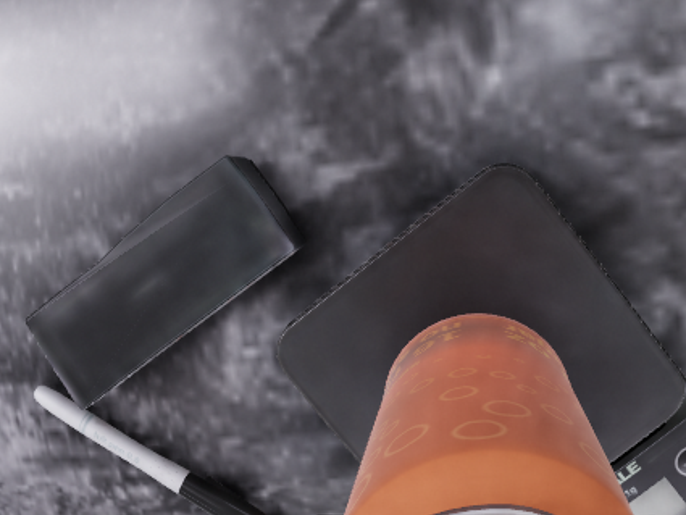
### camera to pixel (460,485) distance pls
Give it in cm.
13.7 centimetres, roughly.

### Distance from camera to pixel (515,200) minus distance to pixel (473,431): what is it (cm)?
That's about 15.3 centimetres.

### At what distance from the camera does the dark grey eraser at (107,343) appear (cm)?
The camera is 33.7 centimetres from the dark grey eraser at (107,343).

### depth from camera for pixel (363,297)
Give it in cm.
The depth is 31.8 centimetres.

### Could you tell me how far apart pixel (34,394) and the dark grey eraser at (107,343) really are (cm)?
~6.7 centimetres

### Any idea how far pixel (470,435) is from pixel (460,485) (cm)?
Best guess: 1.5 centimetres.

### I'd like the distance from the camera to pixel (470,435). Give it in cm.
It's 15.0 centimetres away.

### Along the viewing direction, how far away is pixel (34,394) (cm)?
Estimated at 37.1 centimetres.

